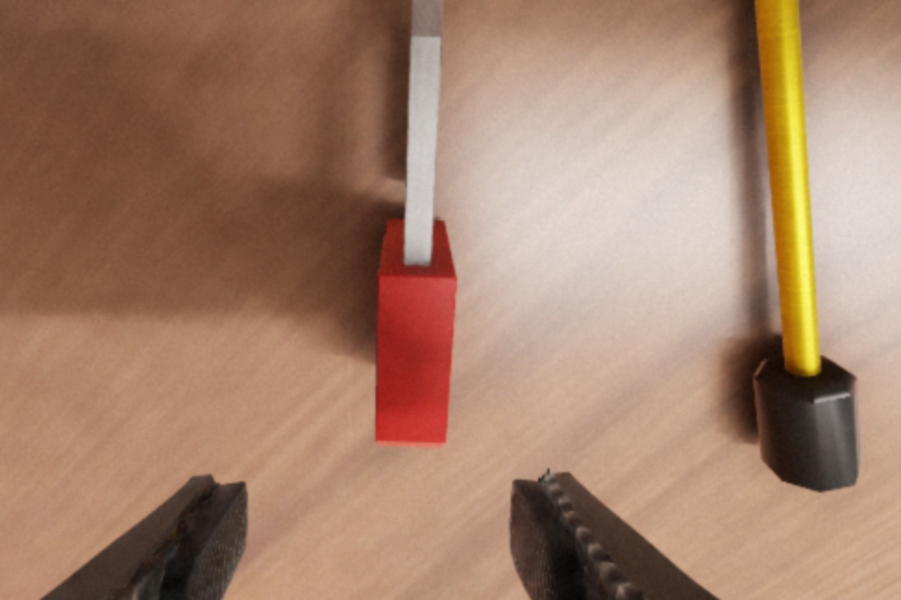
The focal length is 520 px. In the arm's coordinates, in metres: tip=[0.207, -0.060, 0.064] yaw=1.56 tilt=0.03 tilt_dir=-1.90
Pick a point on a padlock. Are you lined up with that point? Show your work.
Padlock: pixel (420, 306)
Where the gripper would land: (387, 402)
Offset right in the picture ~ 0.007 m
Offset up in the picture ~ 0.023 m
Picture right, in the arm's axes = (cos(yaw), sin(yaw)) = (cos(1.56), sin(1.56)) = (0.011, 1.000)
Picture up, in the arm's axes = (-sin(yaw), cos(yaw)) = (-1.000, 0.011)
Move = offset right * picture right + offset up * picture up = 0.007 * (0.011, 1.000) + 0.023 * (-1.000, 0.011) = (-0.023, 0.007) m
Goal = tip + move = (0.207, -0.060) + (-0.023, 0.007) = (0.184, -0.053) m
Distance to move = sqrt((-0.023)**2 + 0.007**2) = 0.024 m
Lined up (within 0.02 m)? 0.024 >= 0.02, so no
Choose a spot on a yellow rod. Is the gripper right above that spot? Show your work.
Yellow rod: pixel (796, 412)
Where the gripper would land: (387, 402)
Offset right in the picture ~ 0.109 m
Offset up in the picture ~ -0.016 m
Picture right, in the arm's axes = (cos(yaw), sin(yaw)) = (cos(1.56), sin(1.56)) = (0.011, 1.000)
Picture up, in the arm's axes = (-sin(yaw), cos(yaw)) = (-1.000, 0.011)
Move = offset right * picture right + offset up * picture up = 0.109 * (0.011, 1.000) + (-0.016) * (-1.000, 0.011) = (0.017, 0.109) m
Goal = tip + move = (0.207, -0.060) + (0.017, 0.109) = (0.224, 0.049) m
Distance to move = sqrt(0.017**2 + 0.109**2) = 0.110 m
Lined up (within 0.02 m)? 0.110 >= 0.02, so no
